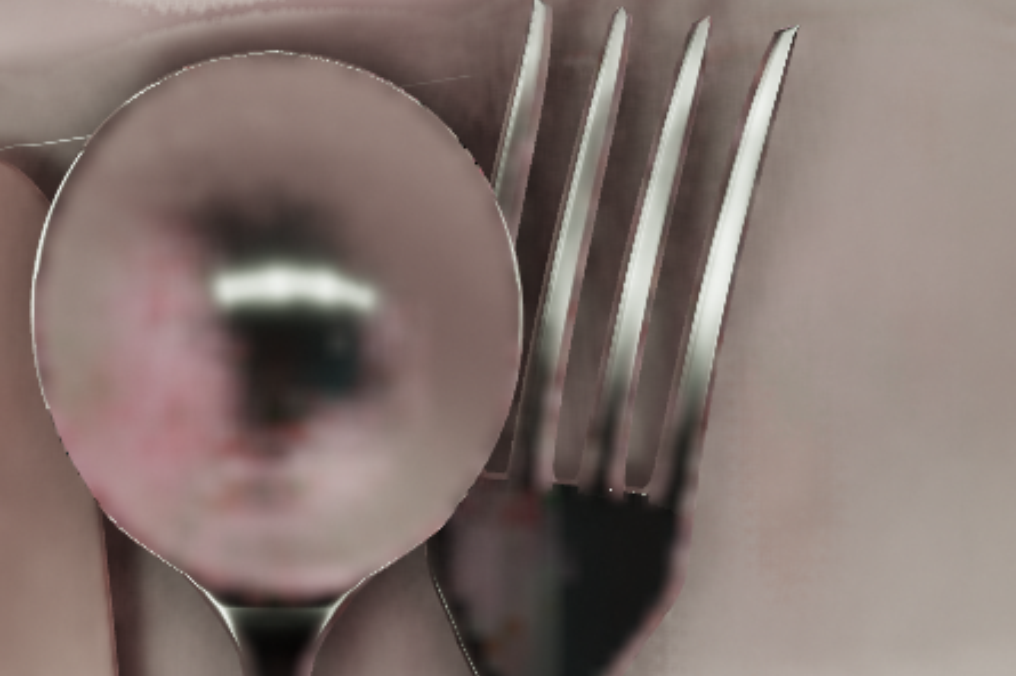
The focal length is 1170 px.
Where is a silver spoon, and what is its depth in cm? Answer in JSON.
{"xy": [275, 334], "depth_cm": 9.6}
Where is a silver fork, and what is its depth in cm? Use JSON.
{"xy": [558, 613], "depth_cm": 10.1}
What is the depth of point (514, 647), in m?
0.101
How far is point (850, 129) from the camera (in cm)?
9.6
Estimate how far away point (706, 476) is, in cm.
10.2
